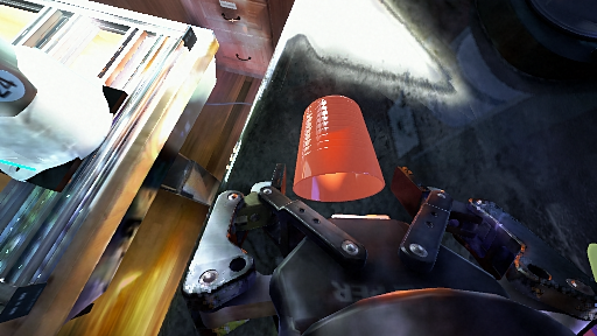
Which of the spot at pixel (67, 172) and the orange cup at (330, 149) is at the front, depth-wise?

Of the spot at pixel (67, 172) and the orange cup at (330, 149), nearest the camera position is the orange cup at (330, 149).

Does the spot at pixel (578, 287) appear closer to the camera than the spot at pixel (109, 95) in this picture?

Yes

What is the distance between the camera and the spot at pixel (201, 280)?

The spot at pixel (201, 280) has a depth from the camera of 65 mm.

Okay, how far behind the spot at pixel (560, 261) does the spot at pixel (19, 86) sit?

The spot at pixel (19, 86) sits deeper in the scene than the spot at pixel (560, 261), by 141 mm.

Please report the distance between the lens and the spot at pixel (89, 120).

The spot at pixel (89, 120) is at a depth of 286 mm.

